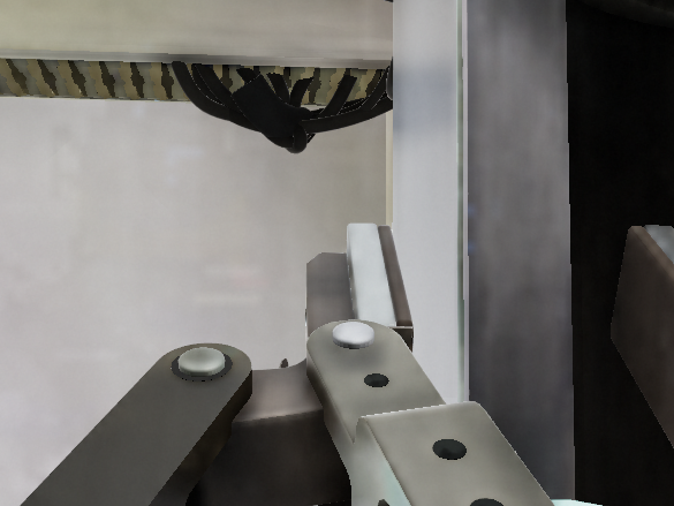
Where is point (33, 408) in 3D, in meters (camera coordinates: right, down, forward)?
(-0.135, 0.069, 0.429)

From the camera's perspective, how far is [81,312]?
437mm

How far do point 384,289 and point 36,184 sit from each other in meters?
0.341

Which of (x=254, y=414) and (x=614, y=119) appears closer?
(x=254, y=414)

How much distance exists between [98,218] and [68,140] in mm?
40

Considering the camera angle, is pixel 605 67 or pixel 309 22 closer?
pixel 605 67

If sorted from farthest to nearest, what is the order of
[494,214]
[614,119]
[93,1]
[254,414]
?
[93,1] → [614,119] → [494,214] → [254,414]

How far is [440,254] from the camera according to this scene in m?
0.181

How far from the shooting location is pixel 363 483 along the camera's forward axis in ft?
0.327

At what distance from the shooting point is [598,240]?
24.3cm

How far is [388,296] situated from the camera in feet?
0.441

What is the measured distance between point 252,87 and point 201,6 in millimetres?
38

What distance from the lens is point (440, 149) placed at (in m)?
0.184

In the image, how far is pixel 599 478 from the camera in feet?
0.767

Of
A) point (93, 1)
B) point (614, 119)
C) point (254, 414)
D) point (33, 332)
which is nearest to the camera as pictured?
point (254, 414)

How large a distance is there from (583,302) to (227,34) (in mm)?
207

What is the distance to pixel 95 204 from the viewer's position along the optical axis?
444mm

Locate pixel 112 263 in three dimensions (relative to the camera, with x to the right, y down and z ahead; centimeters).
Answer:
(-10.2, 0.5, 44.1)

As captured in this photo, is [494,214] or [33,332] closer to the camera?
[494,214]

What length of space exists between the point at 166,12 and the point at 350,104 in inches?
3.43

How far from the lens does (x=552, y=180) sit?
158mm

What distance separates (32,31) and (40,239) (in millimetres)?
101

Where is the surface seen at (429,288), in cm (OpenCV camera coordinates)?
(1.8, 0.7, 19.7)
